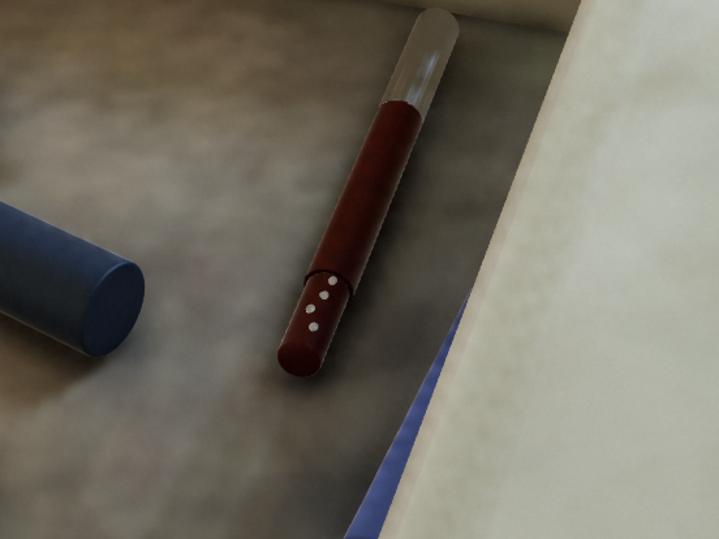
Report the depth value at the dark red cosmetic pen at (404, 124). Use millimetres. Reply in plain English.
Somewhere near 409 mm.

Can you tell how far the surface at (308, 231) is from the camera? Use millimetres. Reply in plain English.
Somewhere near 396 mm.

the surface at (711, 298) further from lens than the surface at (625, 86)
No.

More than 1000 mm between the camera and the surface at (498, 13)?
No.

depth from camera for the surface at (637, 207)
Use millimetres. Reply in plain English.
202 mm, roughly.

Not the pixel distance, the real one: how far is the surface at (340, 279) from the dark red cosmetic pen at (404, 124)? Use millimetres. Reply in plain English.
Best guess: 56 mm.

Straight-line distance, the surface at (625, 86) to the surface at (711, 298)? Use millimetres. Reply in plain English.
It comes to 40 mm.

